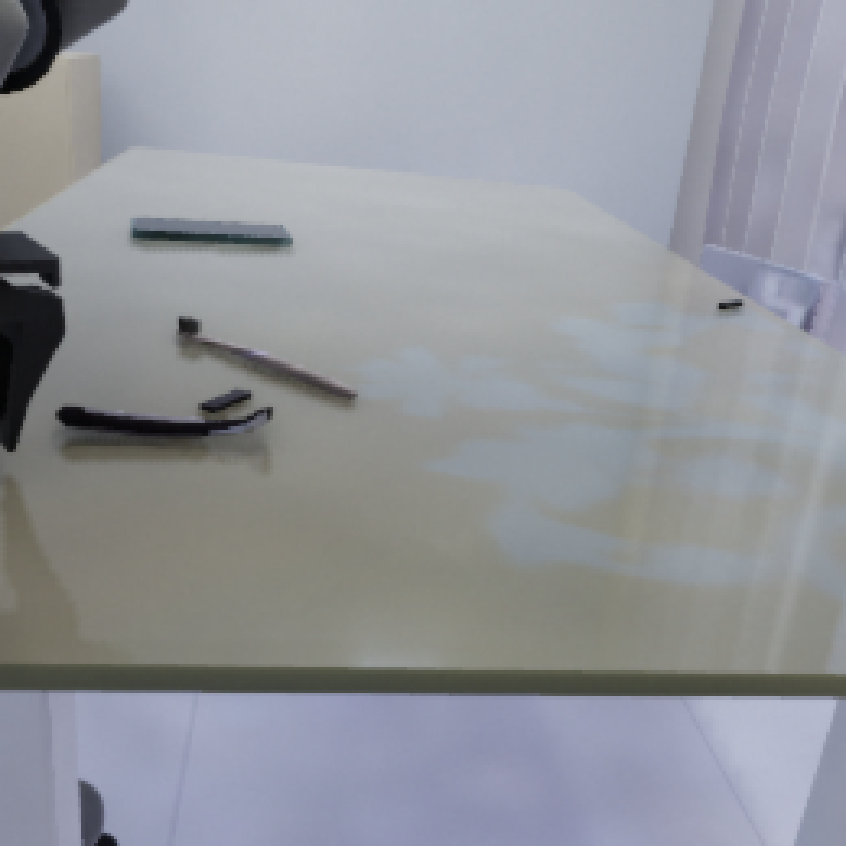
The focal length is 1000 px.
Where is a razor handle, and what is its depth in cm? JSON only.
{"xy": [167, 424], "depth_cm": 55.2}
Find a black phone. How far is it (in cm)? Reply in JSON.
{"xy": [268, 235], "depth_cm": 109.3}
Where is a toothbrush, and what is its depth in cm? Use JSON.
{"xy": [313, 379], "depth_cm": 66.4}
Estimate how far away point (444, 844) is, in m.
1.328
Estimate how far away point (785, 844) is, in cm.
140.1
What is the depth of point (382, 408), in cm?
64.6
